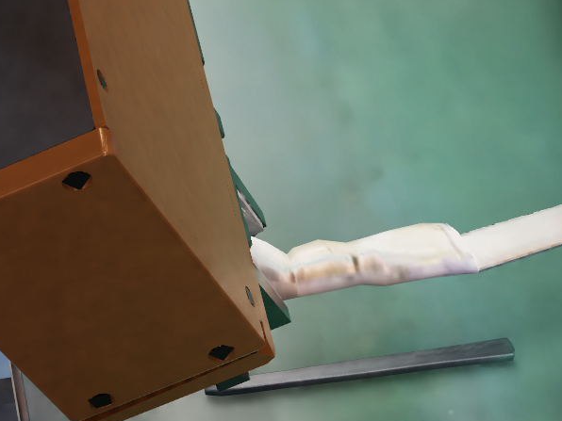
[request] does the grey metal stick near (350, 368) sit further than 500 millimetres away from the lens
Answer yes or no.
[reply] yes
[request] the camera and the point at (311, 152) less than 2000 millimetres apart? Answer yes or no.
[reply] yes
[request] Looking at this photo, what's the depth of the point at (519, 373)? Answer in a sentence.
[reply] The estimated depth of the point at (519, 373) from the camera is 620 millimetres.
[request] Roughly how much farther back than the point at (556, 364) is the point at (537, 10)? Answer in a sentence.
[reply] Compared with the point at (556, 364), the point at (537, 10) is farther from the lens by 119 millimetres.
[request] What distance is the point at (293, 150) from the camera at? Answer in a sentence.
[reply] The point at (293, 150) has a depth from the camera of 691 millimetres.
[request] Find the depth of the point at (17, 99). Answer in a sentence.
[reply] The distance from the camera to the point at (17, 99) is 432 millimetres.
[request] Work out how far the point at (19, 121) is from the camera's viewpoint. Answer in a sentence.
[reply] The camera is separated from the point at (19, 121) by 429 millimetres.
